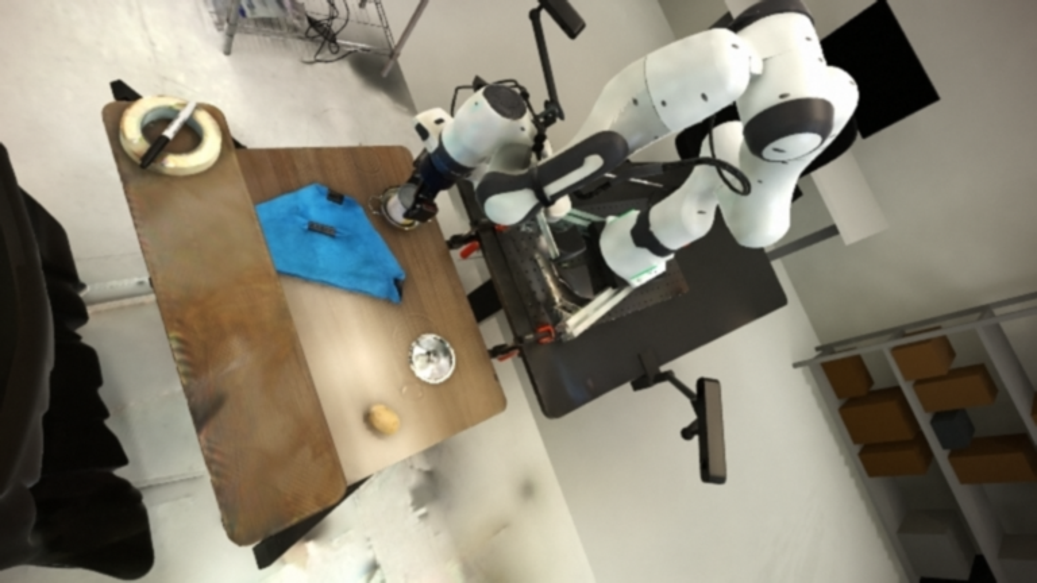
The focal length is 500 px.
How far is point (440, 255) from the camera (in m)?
1.08
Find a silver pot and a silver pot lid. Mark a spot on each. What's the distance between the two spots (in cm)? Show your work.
Silver pot: pixel (388, 219), depth ≈ 100.4 cm
Silver pot lid: pixel (427, 359), depth ≈ 97.9 cm
Difference across the image ≈ 28.9 cm
Depth difference = 100.4 - 97.9 = 2.5 cm
Distance = √(difference across the image² + depth difference²) = √(28.9² + 2.5²) = 29.0 cm
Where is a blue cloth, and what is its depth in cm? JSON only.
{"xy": [317, 251], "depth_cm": 92.1}
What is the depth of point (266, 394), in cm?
68.6
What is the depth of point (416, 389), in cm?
95.0
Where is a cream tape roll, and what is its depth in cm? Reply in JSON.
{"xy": [200, 154], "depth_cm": 71.9}
